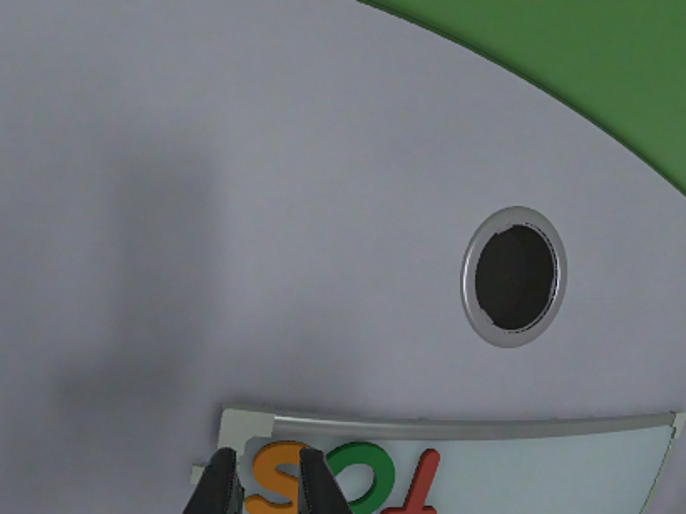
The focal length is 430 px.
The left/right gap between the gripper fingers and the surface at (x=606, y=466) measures 220 mm right.
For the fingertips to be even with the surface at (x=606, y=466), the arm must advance 57 mm.
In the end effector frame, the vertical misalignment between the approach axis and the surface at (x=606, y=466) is 127 mm down.
